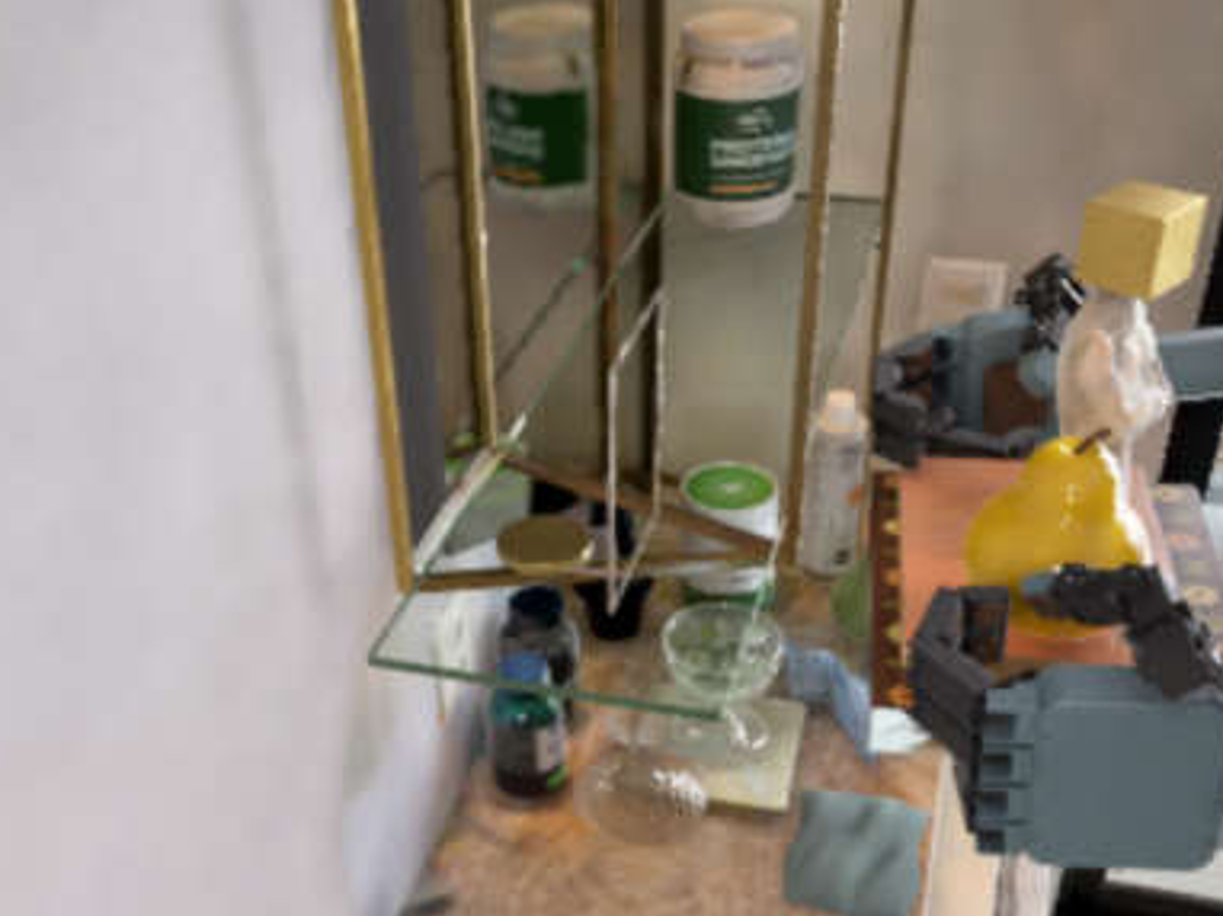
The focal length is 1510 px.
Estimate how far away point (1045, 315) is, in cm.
98.6
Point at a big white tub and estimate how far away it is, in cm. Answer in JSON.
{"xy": [734, 123], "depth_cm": 146.7}
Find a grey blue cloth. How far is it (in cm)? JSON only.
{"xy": [824, 872], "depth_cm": 129.4}
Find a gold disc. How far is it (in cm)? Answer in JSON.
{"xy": [545, 552], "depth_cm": 104.2}
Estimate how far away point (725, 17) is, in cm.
149.3
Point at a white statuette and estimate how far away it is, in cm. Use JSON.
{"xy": [1115, 251], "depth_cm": 81.3}
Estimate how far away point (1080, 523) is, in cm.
79.6
